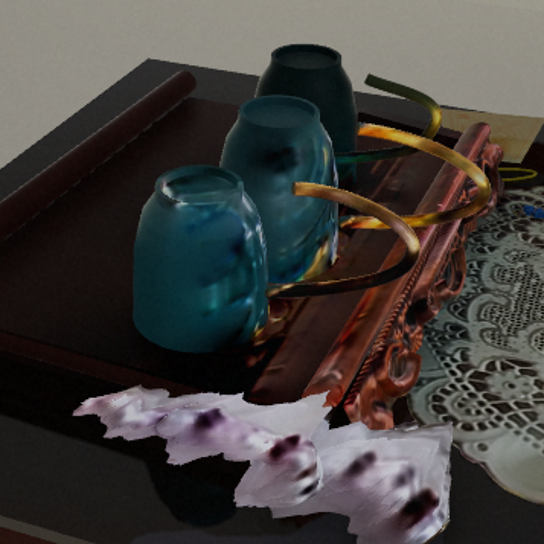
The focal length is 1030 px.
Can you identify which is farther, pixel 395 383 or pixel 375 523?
pixel 395 383

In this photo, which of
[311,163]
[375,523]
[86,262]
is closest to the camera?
[375,523]

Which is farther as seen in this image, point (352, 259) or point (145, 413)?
point (352, 259)

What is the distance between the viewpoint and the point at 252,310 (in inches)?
21.78

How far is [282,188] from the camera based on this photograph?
58.0cm

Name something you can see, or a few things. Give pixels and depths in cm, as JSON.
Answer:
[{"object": "teal cup", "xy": [179, 297], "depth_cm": 53.5}]

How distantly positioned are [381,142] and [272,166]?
22.0cm

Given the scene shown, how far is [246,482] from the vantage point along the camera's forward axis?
1.510 feet

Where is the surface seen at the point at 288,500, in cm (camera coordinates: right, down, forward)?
(0.7, 10.0, 45.2)

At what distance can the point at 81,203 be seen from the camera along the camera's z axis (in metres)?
0.69

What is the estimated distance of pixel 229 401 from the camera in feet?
1.51

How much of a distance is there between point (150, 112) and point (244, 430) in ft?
1.26

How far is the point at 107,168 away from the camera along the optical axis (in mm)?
732

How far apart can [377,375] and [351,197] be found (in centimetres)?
9.2

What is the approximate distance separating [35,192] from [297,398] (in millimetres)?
242

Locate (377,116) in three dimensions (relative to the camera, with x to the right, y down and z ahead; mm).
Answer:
(82, -121, 793)

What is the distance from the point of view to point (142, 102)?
2.542ft

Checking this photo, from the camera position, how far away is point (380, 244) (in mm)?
649
